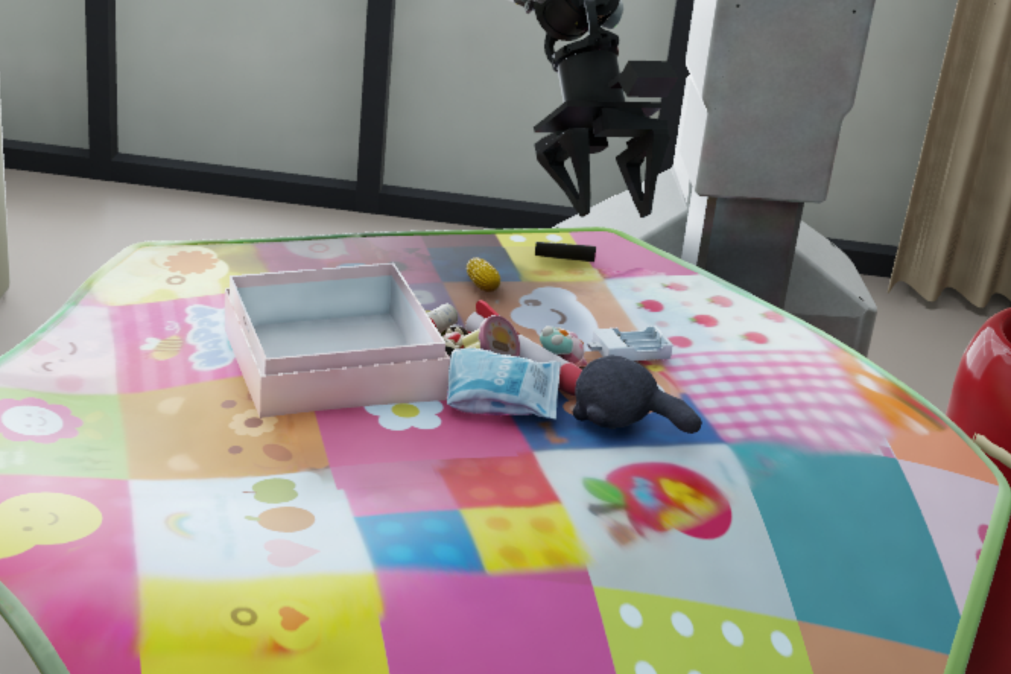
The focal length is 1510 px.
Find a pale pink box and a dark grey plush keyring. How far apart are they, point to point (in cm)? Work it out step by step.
Pale pink box: pixel (380, 379), depth ≈ 155.9 cm
Dark grey plush keyring: pixel (605, 391), depth ≈ 151.2 cm
Gap across the image ≈ 22.2 cm
Depth gap = 155.9 − 151.2 = 4.7 cm
Total distance = √(gap across the image² + depth gap²) = √(22.2² + 4.7²) = 22.7 cm
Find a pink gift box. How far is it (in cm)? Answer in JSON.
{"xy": [342, 311], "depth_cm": 173.6}
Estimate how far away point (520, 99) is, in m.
3.113
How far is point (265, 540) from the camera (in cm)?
133.4
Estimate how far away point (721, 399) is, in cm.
159.8
